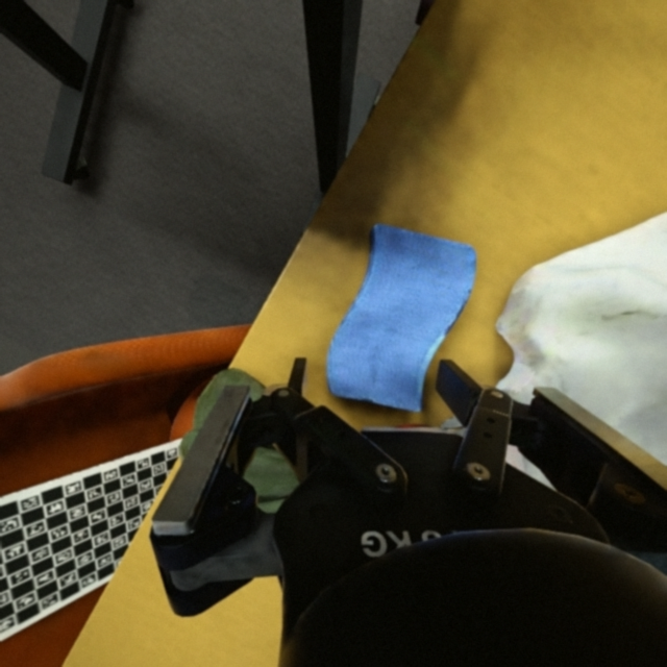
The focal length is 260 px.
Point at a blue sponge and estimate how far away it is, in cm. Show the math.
Position in the image: (396, 363)
Edges: (371, 402), (429, 235)
Size in pixels = √((429 − 371)² + (402 − 235)²) = 177 px
Real size ≈ 10.6 cm
Distance from the camera = focal length × real size / size in pixels = 260 × 10.6 / 177 = 15.6 cm
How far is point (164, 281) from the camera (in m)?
0.90
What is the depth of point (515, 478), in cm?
7.7
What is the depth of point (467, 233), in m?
0.17
